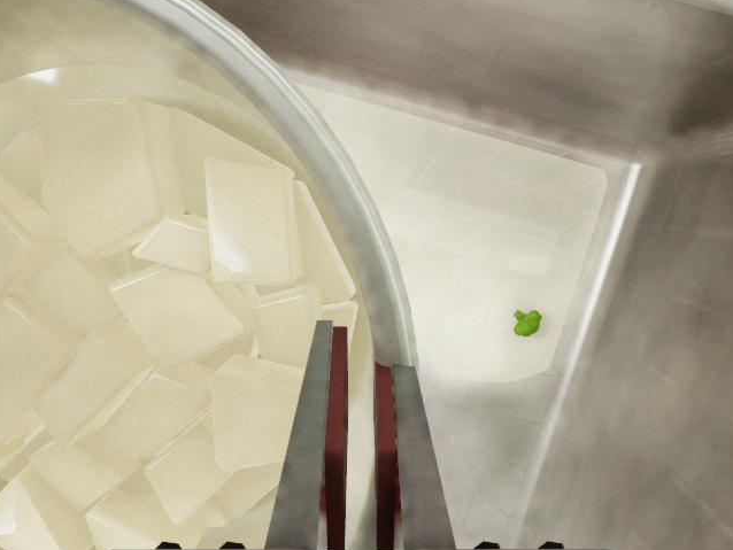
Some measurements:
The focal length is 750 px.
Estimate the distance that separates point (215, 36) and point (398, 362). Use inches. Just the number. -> 2.7
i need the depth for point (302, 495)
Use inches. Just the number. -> 4.2
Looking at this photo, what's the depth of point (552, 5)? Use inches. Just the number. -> 13.5
